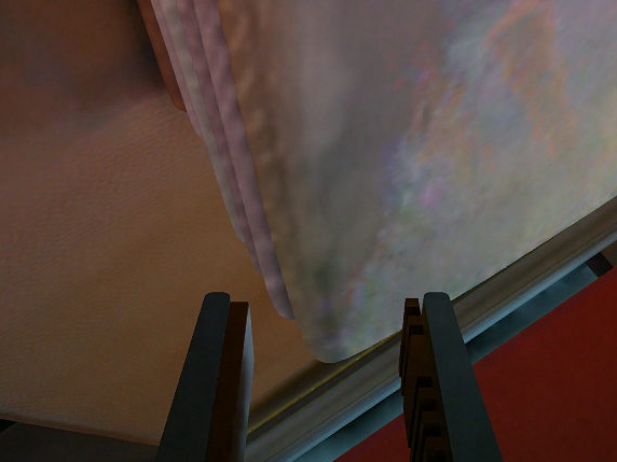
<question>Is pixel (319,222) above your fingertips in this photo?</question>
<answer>yes</answer>
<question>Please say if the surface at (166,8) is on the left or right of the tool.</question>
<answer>left</answer>
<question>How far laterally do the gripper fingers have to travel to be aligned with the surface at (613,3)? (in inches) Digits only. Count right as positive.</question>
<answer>2.0</answer>
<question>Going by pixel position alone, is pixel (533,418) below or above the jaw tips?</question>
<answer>below</answer>
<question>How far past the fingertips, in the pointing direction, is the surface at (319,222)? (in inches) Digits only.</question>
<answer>1.2</answer>
